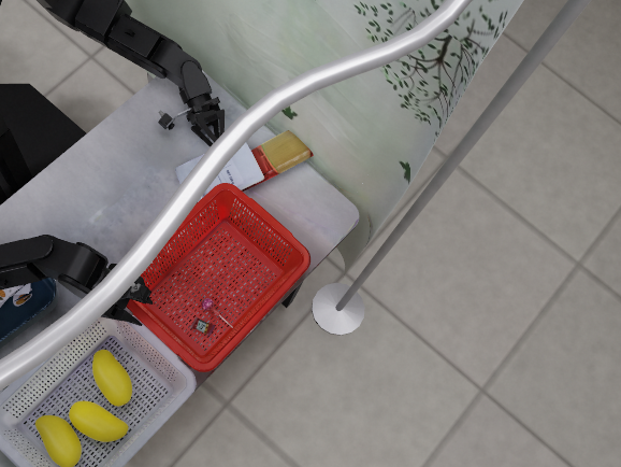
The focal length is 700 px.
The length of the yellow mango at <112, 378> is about 0.12 m.
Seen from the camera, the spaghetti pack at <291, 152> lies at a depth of 1.64 m.
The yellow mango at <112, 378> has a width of 0.06 m.
